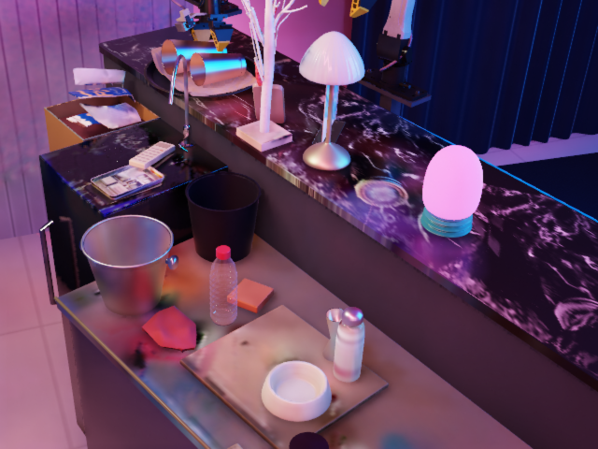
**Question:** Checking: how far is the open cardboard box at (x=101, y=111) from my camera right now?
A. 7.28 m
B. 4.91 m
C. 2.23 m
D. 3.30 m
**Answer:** C. 2.23 m

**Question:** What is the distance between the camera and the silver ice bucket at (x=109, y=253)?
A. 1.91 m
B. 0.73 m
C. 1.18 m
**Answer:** A. 1.91 m

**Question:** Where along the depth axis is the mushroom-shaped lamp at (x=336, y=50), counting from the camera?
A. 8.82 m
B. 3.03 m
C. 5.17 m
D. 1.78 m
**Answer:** D. 1.78 m

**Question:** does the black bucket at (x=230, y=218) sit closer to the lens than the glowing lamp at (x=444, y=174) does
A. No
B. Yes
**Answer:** A. No

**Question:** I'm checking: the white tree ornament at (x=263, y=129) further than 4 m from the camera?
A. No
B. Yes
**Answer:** A. No

